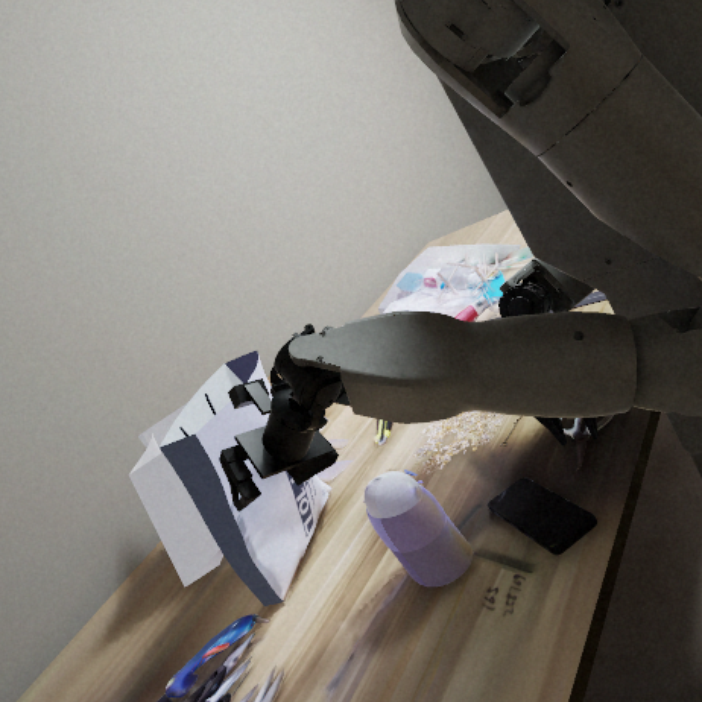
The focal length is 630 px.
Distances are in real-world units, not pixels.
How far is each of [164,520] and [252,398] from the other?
570mm

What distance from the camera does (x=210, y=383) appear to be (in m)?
1.13

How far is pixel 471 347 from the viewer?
2.015 feet

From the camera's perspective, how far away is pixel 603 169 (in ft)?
1.75

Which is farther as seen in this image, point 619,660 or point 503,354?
point 619,660

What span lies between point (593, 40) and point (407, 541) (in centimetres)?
61.1

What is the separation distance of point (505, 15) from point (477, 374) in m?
0.31

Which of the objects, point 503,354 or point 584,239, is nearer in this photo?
point 503,354

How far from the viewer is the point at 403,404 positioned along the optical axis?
638mm

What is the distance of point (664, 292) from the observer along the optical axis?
2.473 feet

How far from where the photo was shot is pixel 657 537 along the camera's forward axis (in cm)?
169.0

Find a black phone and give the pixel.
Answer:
(520, 511)

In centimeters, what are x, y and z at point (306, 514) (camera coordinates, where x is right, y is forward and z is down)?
(-7.7, 108.9, 28.2)

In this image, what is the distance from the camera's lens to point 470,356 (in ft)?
2.01

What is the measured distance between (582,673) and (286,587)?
20.36 inches

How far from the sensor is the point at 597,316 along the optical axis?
60.9 centimetres

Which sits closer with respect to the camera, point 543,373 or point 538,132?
point 538,132

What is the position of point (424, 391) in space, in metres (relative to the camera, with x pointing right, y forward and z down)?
(0.071, 0.610, 0.039)
